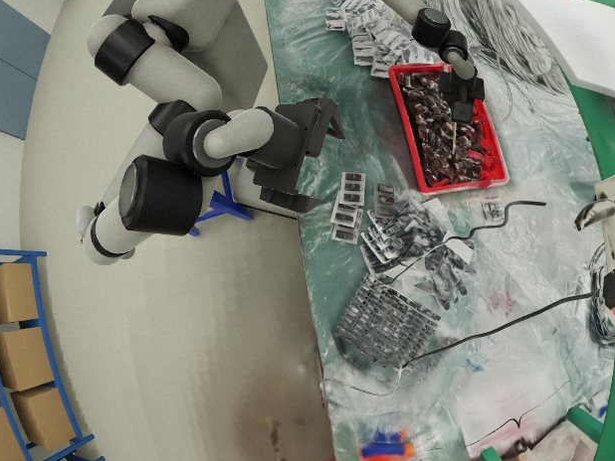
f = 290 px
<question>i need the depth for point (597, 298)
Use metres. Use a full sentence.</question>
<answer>Point (597, 298) lies at roughly 0.56 m from the camera.</answer>
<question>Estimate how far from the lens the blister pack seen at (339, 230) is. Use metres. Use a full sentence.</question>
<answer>The estimated depth of the blister pack seen at (339, 230) from the camera is 0.72 m.</answer>
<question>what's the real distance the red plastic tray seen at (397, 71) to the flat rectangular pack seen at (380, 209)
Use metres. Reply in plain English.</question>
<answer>Straight-line distance, the red plastic tray seen at (397, 71) to the flat rectangular pack seen at (380, 209): 0.39 m.</answer>
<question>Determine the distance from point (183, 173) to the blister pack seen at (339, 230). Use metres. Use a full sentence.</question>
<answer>Point (183, 173) and the blister pack seen at (339, 230) are 0.53 m apart.</answer>
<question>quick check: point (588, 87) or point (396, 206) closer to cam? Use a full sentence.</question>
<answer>Of point (588, 87) and point (396, 206), nearest the camera position is point (588, 87).</answer>
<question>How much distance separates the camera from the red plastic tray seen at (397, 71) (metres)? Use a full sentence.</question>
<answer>From the viewpoint of this photo, the red plastic tray seen at (397, 71) is 0.69 m away.</answer>
